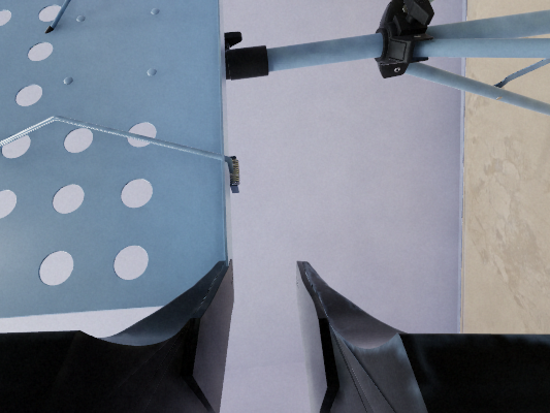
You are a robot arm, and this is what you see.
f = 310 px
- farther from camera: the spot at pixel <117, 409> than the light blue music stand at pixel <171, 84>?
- no
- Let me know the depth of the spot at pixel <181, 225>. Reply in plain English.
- The spot at pixel <181, 225> has a depth from the camera of 18.0 cm.
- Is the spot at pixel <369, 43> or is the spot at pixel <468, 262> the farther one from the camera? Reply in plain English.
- Out of the spot at pixel <369, 43> and the spot at pixel <468, 262>, the one further from the camera is the spot at pixel <468, 262>.
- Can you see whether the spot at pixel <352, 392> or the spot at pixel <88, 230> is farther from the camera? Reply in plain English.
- Between the spot at pixel <88, 230> and the spot at pixel <352, 392>, the one that lies farther from the camera is the spot at pixel <88, 230>.
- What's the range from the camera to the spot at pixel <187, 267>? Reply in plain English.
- The scene depth at the spot at pixel <187, 267> is 17.1 cm.
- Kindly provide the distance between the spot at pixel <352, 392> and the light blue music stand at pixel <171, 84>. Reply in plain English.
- Going straight from the spot at pixel <352, 392> to the light blue music stand at pixel <171, 84> covers 21.9 cm.
